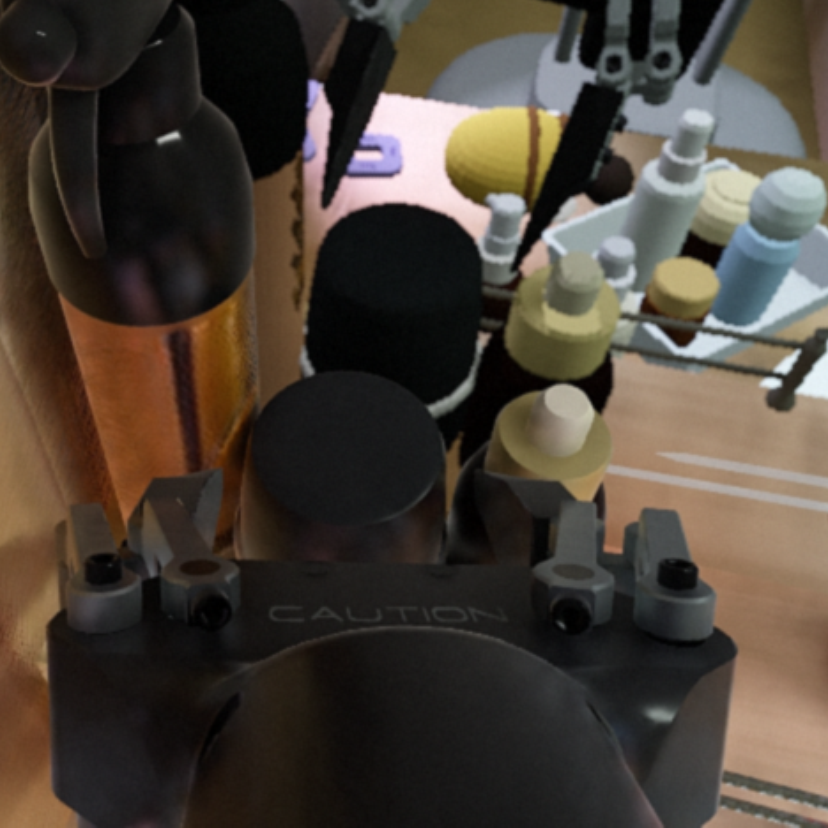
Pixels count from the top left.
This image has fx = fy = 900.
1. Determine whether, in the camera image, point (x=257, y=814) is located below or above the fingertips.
Point (x=257, y=814) appears below the fingertips in the camera image.
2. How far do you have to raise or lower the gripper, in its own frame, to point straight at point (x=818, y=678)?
Estimate: 7cm down.
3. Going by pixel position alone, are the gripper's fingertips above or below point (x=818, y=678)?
In the image, the gripper's fingertips are above point (x=818, y=678).
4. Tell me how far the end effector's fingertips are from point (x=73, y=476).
About 10cm.
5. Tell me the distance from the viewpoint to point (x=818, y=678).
Maybe 28cm.
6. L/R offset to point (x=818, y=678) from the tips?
Approximately 15cm right.
